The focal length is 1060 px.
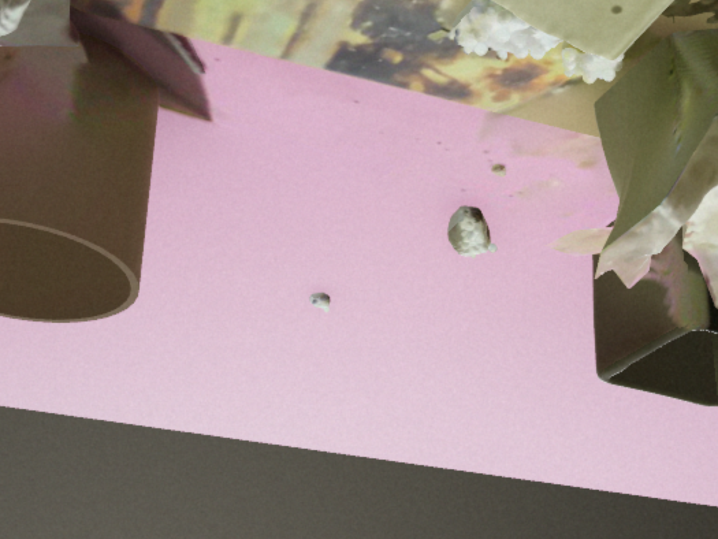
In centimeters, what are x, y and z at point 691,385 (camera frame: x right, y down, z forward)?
(16.1, 5.6, 50.5)

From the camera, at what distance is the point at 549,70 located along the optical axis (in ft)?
1.309

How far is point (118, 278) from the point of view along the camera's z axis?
42.3cm

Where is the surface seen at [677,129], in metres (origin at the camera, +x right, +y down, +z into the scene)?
(0.109, -0.048, 0.354)

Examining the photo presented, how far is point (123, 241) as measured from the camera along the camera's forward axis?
1.259 ft

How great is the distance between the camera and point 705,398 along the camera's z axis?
1.656 ft

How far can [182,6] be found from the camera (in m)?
0.382

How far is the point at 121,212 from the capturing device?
38.5cm

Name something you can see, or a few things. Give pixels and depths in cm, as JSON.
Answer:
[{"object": "brown cup", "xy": [6, 177], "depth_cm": 36.6}]

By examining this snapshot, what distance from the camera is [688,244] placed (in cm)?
41.2

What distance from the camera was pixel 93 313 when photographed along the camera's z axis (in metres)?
0.425
